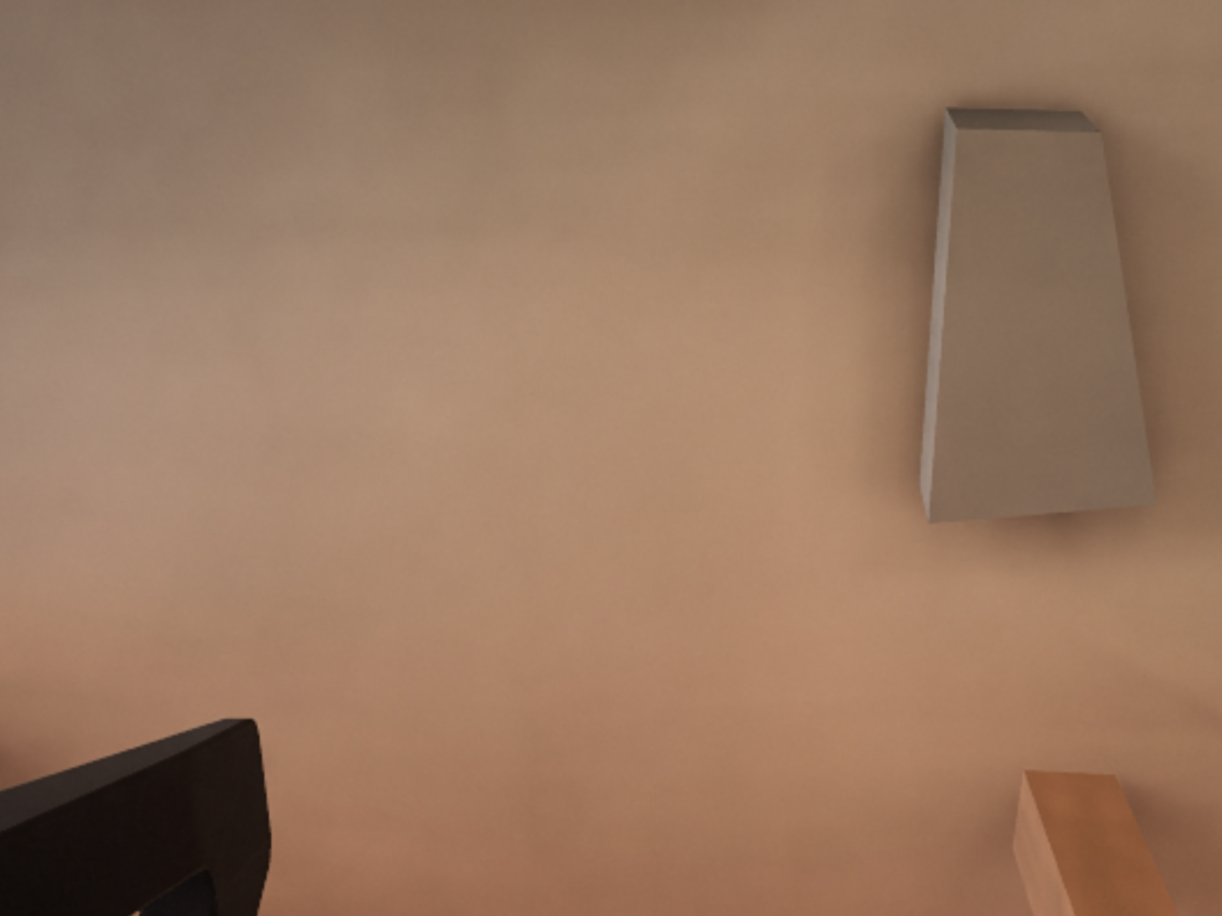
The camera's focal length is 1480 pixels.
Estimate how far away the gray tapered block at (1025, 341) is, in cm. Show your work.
True size ~ 15.2 cm
Edges: (1006, 109), (1040, 514)
Apparent size = sqrt((1040 - 1006)**2 + (514 - 109)**2) = 406 px
Distance from the camera = focal length * true size / apparent size = 1480 * 15.2 / 406 = 55.4 cm
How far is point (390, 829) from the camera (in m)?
0.663
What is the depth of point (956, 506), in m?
0.566
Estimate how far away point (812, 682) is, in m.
0.634
